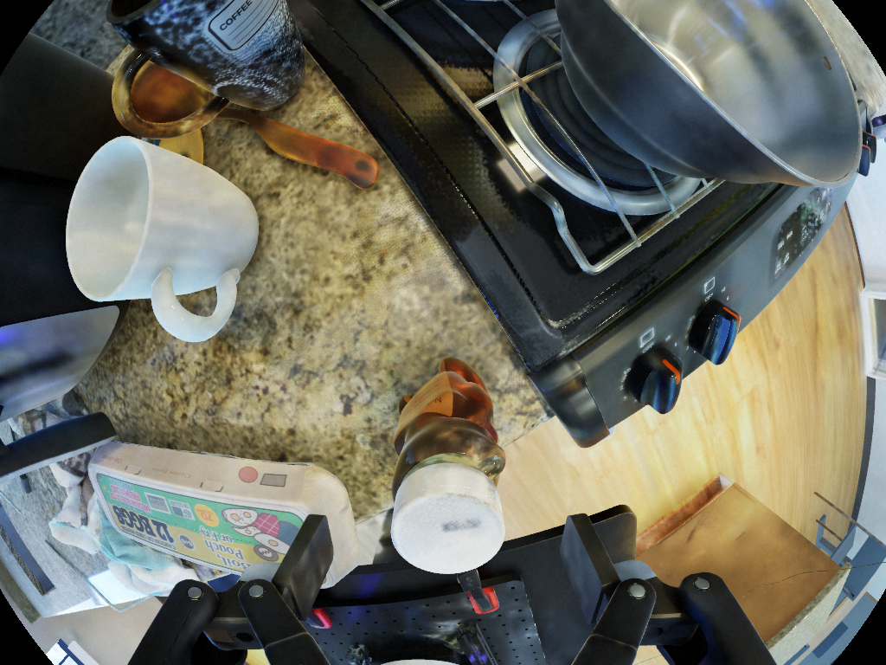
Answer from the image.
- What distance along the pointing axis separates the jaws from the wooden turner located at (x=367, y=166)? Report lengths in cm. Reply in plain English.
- The remaining forward travel before the fingers are even with the wooden turner located at (x=367, y=166) is 12.5 centimetres.
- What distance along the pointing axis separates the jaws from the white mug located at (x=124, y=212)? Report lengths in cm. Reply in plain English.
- The remaining forward travel before the fingers are even with the white mug is 5.8 centimetres.
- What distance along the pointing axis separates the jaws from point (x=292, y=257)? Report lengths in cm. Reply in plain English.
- The remaining forward travel before the fingers are even with point (x=292, y=257) is 13.2 centimetres.
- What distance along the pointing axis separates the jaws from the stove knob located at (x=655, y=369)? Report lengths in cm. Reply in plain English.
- The remaining forward travel before the fingers are even with the stove knob located at (x=655, y=369) is 11.2 centimetres.
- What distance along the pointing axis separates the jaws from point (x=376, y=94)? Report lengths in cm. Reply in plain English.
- The remaining forward travel before the fingers are even with point (x=376, y=94) is 11.4 centimetres.
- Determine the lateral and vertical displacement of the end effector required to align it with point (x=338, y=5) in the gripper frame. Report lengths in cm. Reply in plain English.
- To center point (x=338, y=5) on the tool axis, the gripper moves 8.8 centimetres to the left and 33.0 centimetres up.
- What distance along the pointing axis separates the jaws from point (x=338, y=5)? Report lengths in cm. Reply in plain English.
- The remaining forward travel before the fingers are even with point (x=338, y=5) is 12.0 centimetres.
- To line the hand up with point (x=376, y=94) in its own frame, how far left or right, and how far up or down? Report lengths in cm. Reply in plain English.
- In the tool frame, pointing the fingers straight at point (x=376, y=94) calls for a shift of 4.7 centimetres to the left and 22.4 centimetres up.
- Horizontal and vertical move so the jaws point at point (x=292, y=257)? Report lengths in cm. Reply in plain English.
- Lining the jaws up with point (x=292, y=257) requires a translation of 11.1 centimetres to the left and 11.0 centimetres up.
